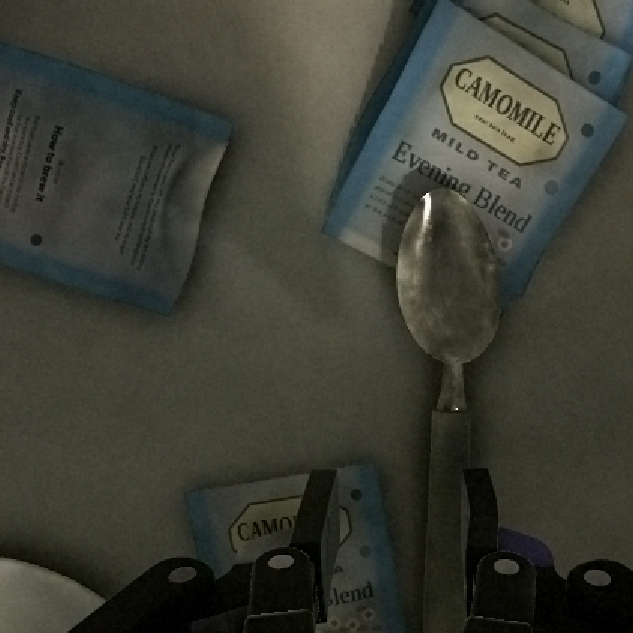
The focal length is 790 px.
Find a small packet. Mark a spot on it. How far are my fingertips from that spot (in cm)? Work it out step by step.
Where the fingertips would meet: at (402, 504), depth ≈ 20.9 cm
Small packet: at (134, 210), depth ≈ 24.8 cm
Ahead = object depth − fingertip depth = 24.8 − 20.9 = 3.9 cm
Right of the fingertips ≈ -8.5 cm
Down from the fingertips ≈ -8.5 cm
Straight-line distance = √(ahead² + right² + down²) = √(3.9² + (-8.5)² + (-8.5)²) = 12.6 cm
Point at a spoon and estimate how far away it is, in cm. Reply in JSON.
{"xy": [464, 288], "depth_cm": 25.1}
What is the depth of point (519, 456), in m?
0.266
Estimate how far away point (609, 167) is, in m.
0.251
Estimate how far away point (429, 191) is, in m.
0.238
